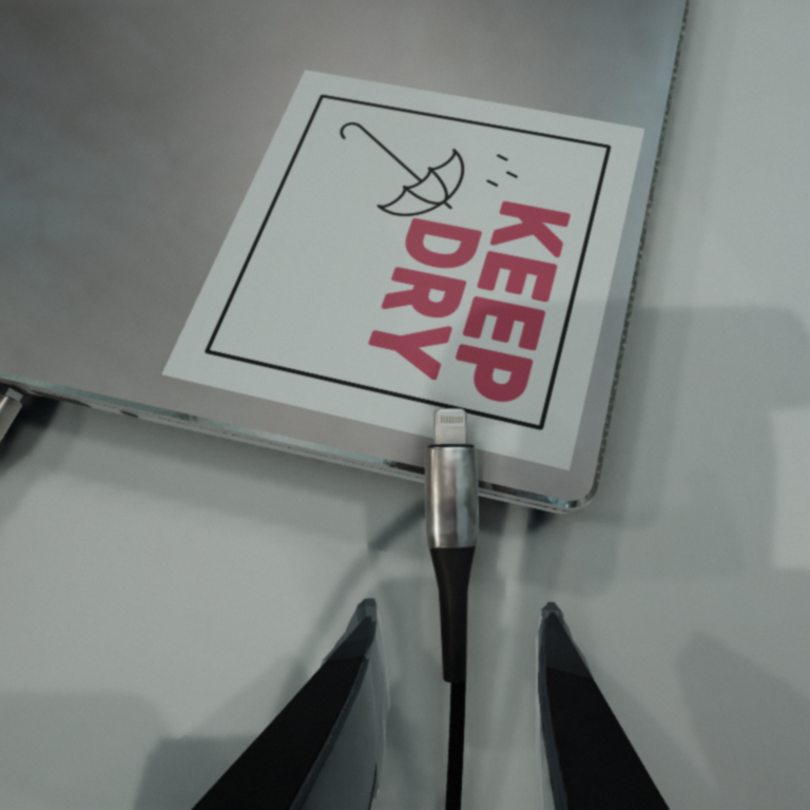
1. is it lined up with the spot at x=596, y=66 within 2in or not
no
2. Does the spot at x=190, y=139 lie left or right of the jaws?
left
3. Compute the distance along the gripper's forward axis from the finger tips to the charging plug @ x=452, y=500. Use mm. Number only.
25
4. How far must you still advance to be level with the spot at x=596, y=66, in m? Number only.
0.114
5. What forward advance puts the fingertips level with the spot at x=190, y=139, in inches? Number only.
3.9
